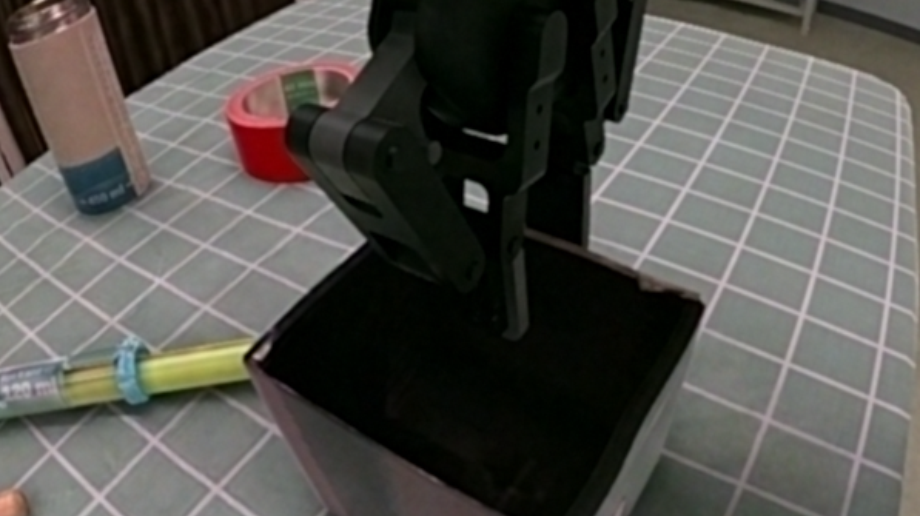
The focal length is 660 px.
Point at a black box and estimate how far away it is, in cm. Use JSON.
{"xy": [404, 419], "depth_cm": 28.9}
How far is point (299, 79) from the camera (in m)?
0.465
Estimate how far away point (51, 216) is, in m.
0.431
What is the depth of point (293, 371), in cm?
21.0
